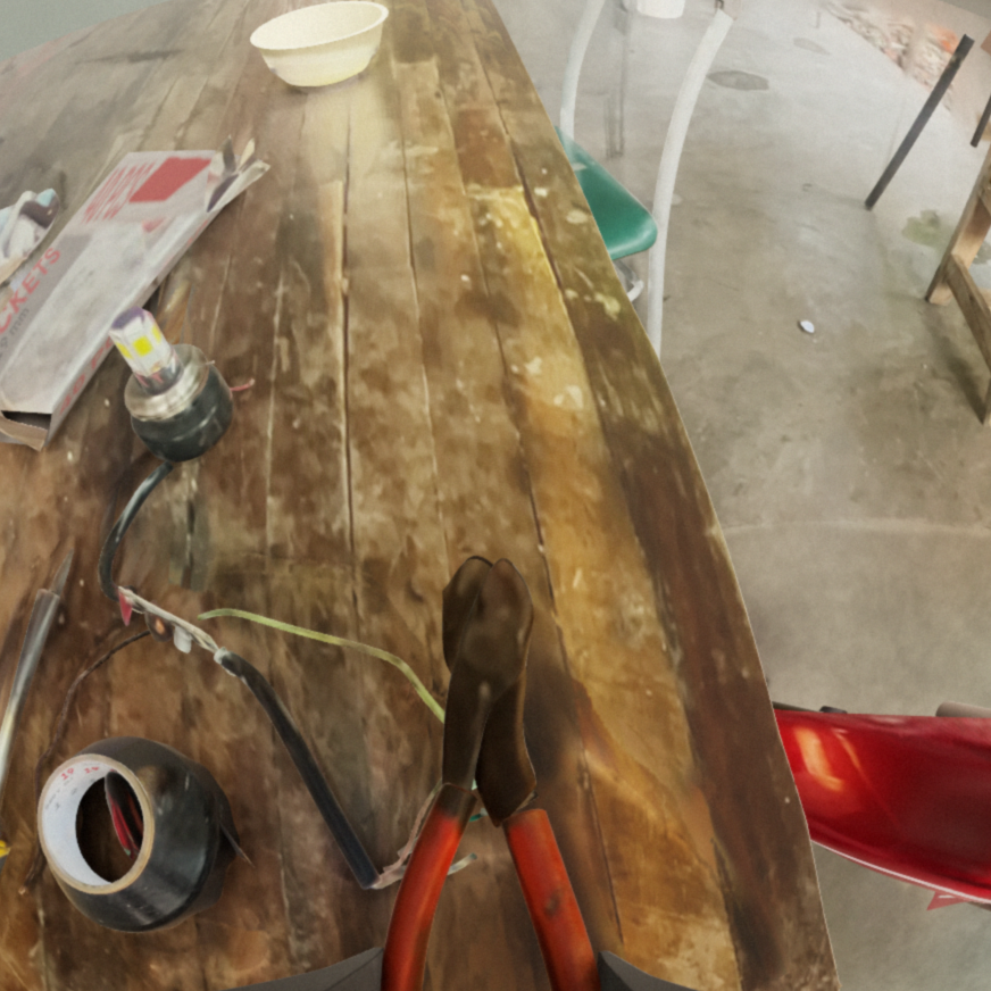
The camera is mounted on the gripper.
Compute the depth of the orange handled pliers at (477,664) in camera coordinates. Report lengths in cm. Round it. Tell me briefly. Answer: Estimated at 19 centimetres.
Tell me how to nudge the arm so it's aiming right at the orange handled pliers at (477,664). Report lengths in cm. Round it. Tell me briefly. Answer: Approximately 0 centimetres to the left and 8 centimetres up.
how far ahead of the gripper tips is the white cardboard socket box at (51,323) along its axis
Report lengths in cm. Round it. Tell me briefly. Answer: About 19 centimetres.
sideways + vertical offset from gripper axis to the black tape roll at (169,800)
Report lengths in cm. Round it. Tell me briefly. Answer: Go 12 centimetres to the left and 2 centimetres up.
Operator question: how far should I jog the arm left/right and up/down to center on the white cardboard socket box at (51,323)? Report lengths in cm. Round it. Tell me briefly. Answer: Move 30 centimetres to the left and 26 centimetres up.
